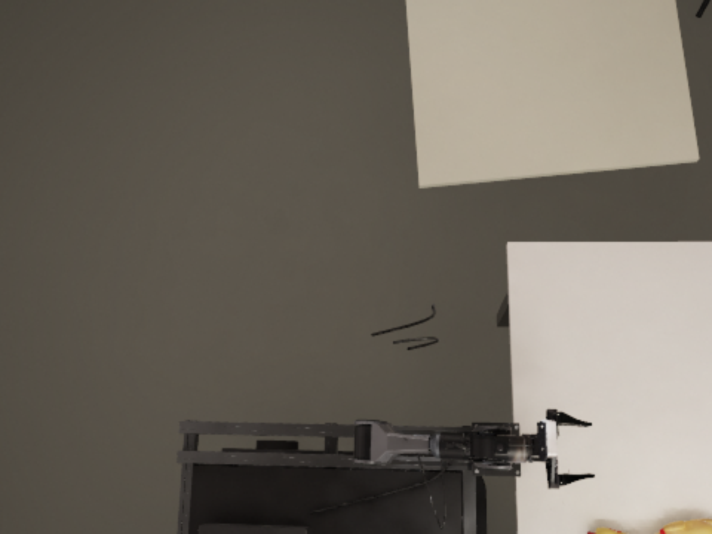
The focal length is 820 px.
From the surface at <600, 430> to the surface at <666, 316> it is 1.1 feet.
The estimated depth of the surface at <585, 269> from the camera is 6.6 feet.
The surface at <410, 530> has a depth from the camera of 6.4 feet.
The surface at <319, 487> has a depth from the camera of 6.6 feet.
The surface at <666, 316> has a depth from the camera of 6.5 feet.
